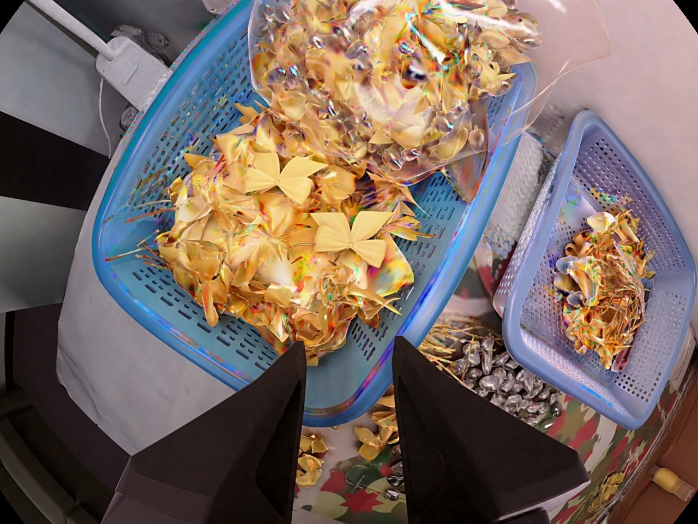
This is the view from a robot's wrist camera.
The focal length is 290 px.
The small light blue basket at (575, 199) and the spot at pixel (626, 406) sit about twenty-three centimetres from each other.
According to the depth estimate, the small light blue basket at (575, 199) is twenty-one centimetres from the camera.
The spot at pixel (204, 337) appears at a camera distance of fourteen centimetres.
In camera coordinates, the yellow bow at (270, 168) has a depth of fifteen centimetres.
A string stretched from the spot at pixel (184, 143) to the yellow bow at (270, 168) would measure eight centimetres.
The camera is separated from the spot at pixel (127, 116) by twenty-nine centimetres.
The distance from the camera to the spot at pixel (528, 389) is nineteen centimetres.
